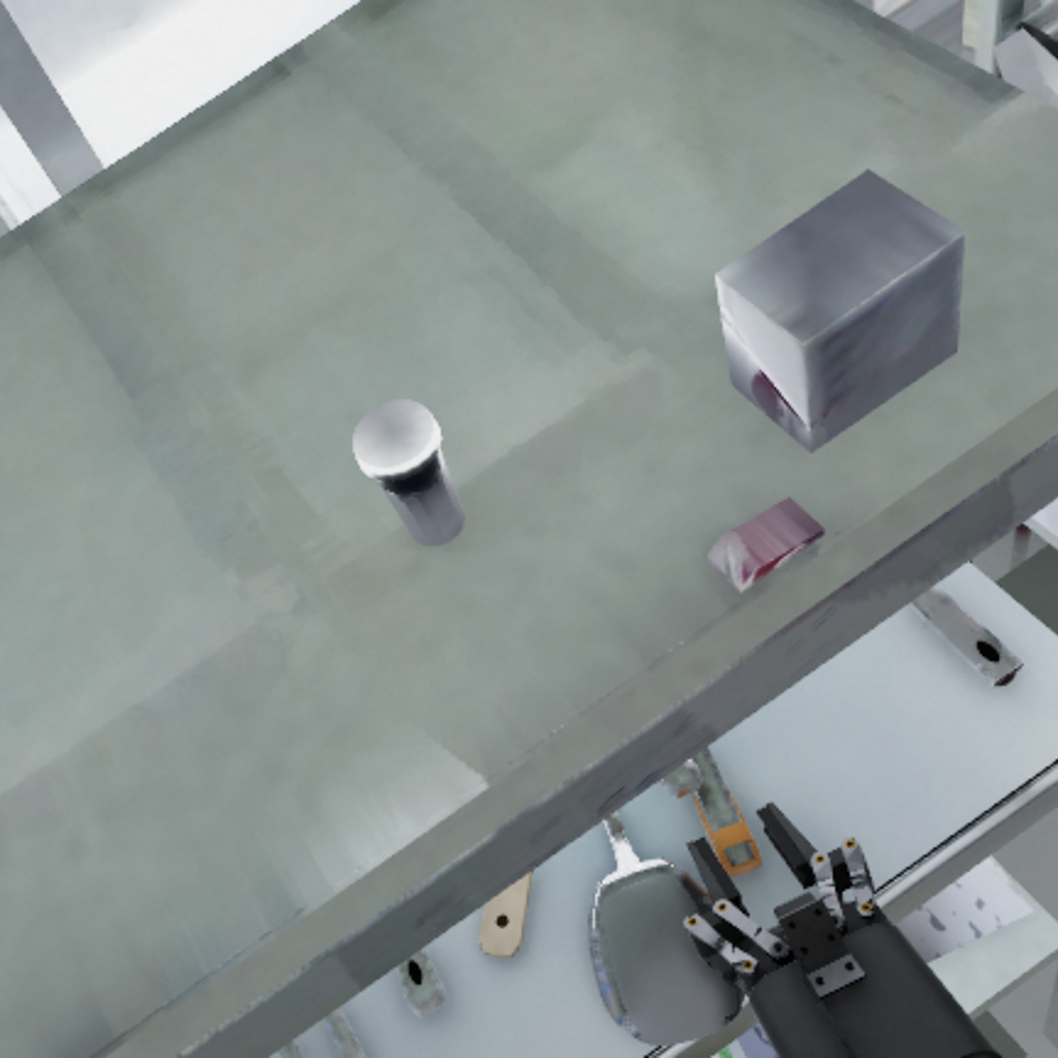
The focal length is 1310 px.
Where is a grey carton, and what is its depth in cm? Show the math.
Pixel: (882, 251)
Opposite edges: (732, 385), (959, 228)
Size in the image = √((959 − 732)² + (385 − 228)²) = 276 px
True size ≈ 10.7 cm
Distance from the camera = focal length × true size ÷ size in the image = 1310 × 10.7 ÷ 276 = 50.8 cm
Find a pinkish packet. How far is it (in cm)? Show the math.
Pixel: (738, 559)
Opposite edges: (720, 572), (807, 511)
Size in the image = √((807 − 720)² + (572 − 511)²) = 106 px
True size ≈ 4.2 cm
Distance from the camera = focal length × true size ÷ size in the image = 1310 × 4.2 ÷ 106 = 51.9 cm
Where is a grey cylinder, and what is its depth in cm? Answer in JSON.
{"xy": [400, 468], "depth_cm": 51.5}
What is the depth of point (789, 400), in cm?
52.0
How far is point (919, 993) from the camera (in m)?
0.688
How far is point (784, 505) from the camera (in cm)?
51.7
